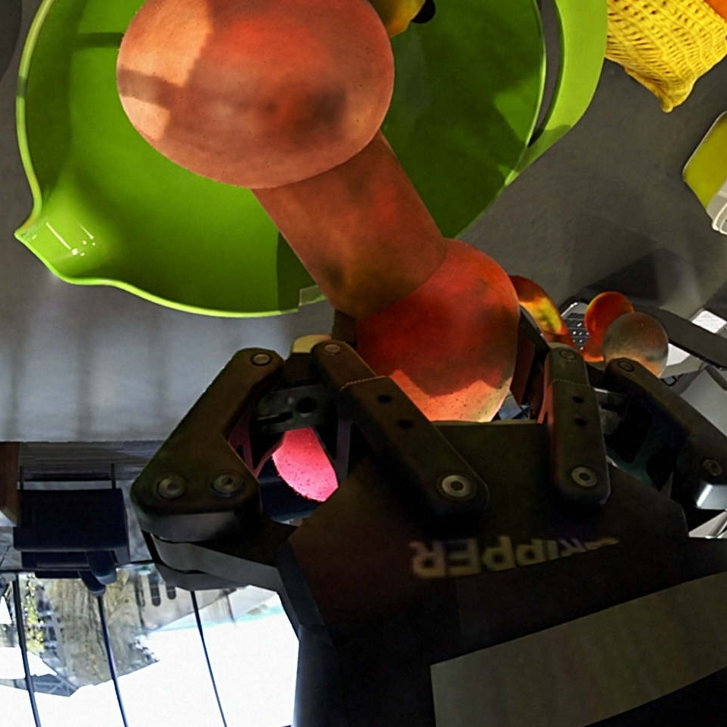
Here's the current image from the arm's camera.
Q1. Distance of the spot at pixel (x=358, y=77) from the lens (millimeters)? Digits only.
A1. 90

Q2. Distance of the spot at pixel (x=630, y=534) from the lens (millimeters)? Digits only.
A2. 70

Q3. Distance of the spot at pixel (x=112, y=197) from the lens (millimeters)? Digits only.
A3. 161

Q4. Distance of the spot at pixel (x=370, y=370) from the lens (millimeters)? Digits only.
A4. 111

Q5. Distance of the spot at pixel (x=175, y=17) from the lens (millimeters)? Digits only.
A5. 78

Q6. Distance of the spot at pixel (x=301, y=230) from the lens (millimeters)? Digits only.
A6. 125

